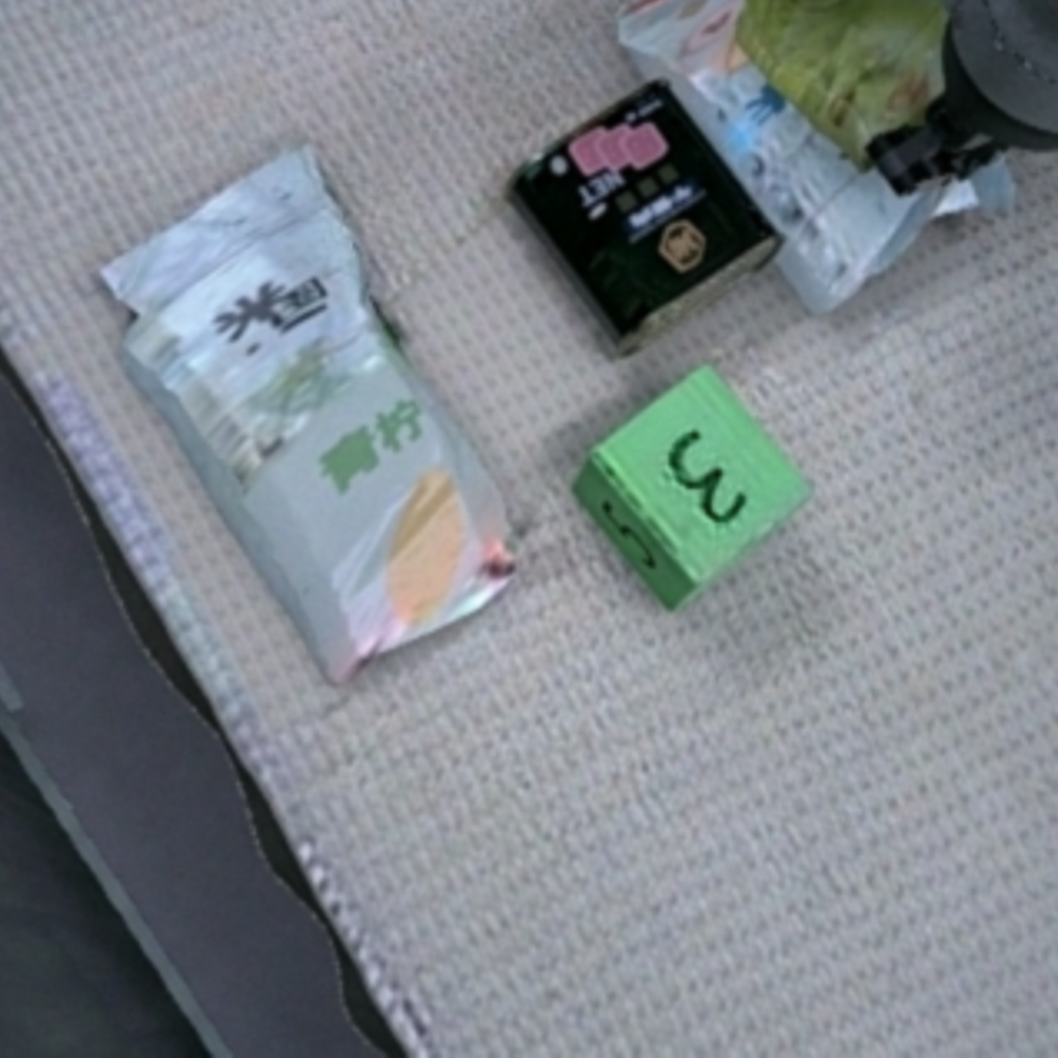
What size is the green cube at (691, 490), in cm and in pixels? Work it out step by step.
Actual size ≈ 7.5 cm
Opposite edges: (632, 416), (744, 556)
Size in the image = sqrt((744 - 632)^2 + (556 - 416)^2) = 179 px
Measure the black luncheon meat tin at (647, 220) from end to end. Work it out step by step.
Actual size ≈ 10.1 cm
Opposite edges: (579, 126), (708, 304)
Size in the image = sqrt((708 - 579)^2 + (304 - 126)^2) = 220 px
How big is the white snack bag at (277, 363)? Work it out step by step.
Actual size ≈ 21.6 cm
Opposite edges: (192, 213), (428, 631)
Size in the image = sqrt((428 - 192)^2 + (631 - 213)^2) = 480 px
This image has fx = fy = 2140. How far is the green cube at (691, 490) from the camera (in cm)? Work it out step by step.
Distance from the camera = focal length * actual size / size in the image = 2140 * 7.5 / 179 = 89.7 cm
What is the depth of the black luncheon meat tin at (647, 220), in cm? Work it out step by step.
Distance from the camera = focal length * actual size / size in the image = 2140 * 10.1 / 220 = 98.2 cm
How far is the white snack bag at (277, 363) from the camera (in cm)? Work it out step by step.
Distance from the camera = focal length * actual size / size in the image = 2140 * 21.6 / 480 = 96.3 cm
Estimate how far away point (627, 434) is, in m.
0.902
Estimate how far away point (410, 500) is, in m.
0.936
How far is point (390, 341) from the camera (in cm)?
96.9
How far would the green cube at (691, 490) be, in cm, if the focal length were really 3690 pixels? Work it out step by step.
Distance from the camera = focal length * actual size / size in the image = 3690 * 7.5 / 179 = 154.6 cm
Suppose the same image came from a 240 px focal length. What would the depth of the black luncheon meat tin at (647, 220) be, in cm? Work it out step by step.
Distance from the camera = focal length * actual size / size in the image = 240 * 10.1 / 220 = 11.0 cm
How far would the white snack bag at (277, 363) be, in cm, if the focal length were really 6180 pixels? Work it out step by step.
Distance from the camera = focal length * actual size / size in the image = 6180 * 21.6 / 480 = 278.1 cm
